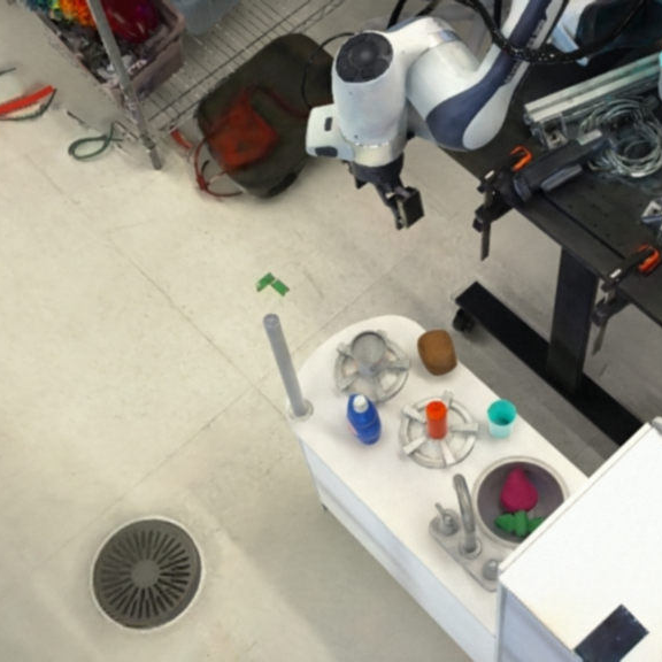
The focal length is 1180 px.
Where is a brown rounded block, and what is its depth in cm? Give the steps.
Location: (429, 343)
Edges: (428, 331), (445, 373)
Size in pixels = √((445 - 428)² + (373 - 331)²) = 45 px
Actual size ≈ 8.0 cm
Depth = focal length × actual size / size in pixels = 1180 × 8.0 / 45 = 209.8 cm
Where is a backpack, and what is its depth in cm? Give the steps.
Location: (261, 147)
Edges: (247, 194), (259, 50)
Size in pixels = √((259 - 247)² + (194 - 50)²) = 144 px
Actual size ≈ 35.0 cm
Depth = focal length × actual size / size in pixels = 1180 × 35.0 / 144 = 286.8 cm
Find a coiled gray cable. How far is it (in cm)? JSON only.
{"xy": [625, 164], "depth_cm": 186.3}
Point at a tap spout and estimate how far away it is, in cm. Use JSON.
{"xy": [469, 535], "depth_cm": 183.5}
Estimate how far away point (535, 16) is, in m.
1.33
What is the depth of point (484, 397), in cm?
206.5
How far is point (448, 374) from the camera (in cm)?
209.2
